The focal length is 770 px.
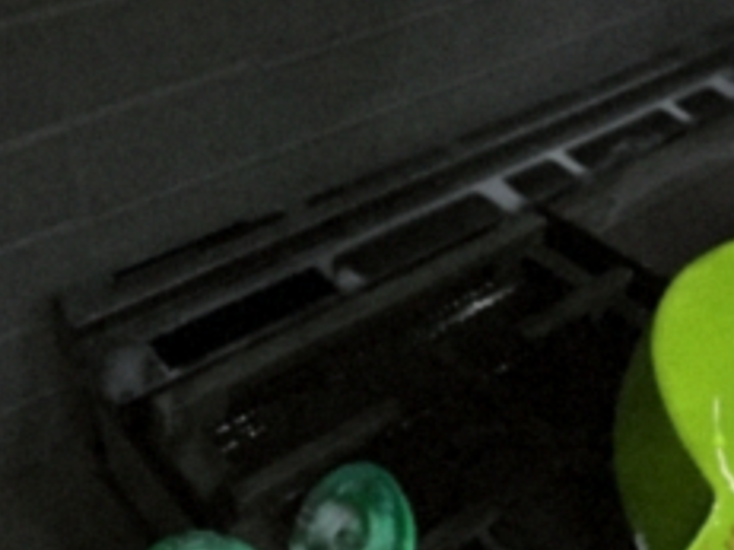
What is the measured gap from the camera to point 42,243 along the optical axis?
33.9cm

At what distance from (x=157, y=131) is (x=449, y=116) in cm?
21.1

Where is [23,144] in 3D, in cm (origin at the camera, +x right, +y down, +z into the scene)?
(-14.2, -5.4, 30.9)

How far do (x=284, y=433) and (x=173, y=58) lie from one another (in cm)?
17.6

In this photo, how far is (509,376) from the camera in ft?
1.50

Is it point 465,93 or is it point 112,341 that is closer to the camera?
point 112,341

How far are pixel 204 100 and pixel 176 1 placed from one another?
0.05 m

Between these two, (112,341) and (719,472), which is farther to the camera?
(112,341)

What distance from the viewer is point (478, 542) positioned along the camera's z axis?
0.34 m

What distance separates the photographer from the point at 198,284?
376 millimetres

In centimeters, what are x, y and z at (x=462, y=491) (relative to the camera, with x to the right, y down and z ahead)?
(4.3, 10.0, 35.9)

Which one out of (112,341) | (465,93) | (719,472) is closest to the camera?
(719,472)

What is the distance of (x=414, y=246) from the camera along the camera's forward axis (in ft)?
1.43

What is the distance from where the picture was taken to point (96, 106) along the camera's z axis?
325 millimetres

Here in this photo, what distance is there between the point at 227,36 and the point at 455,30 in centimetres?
15.7

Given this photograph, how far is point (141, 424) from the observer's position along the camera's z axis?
33.5 cm

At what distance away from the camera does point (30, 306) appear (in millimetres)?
351
